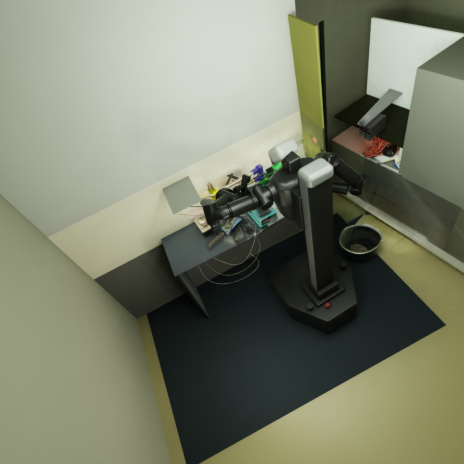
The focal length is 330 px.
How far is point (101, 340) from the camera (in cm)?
216.8
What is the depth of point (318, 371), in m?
2.415
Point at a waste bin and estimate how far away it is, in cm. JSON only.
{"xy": [353, 235], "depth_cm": 298.1}
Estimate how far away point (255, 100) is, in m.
2.119
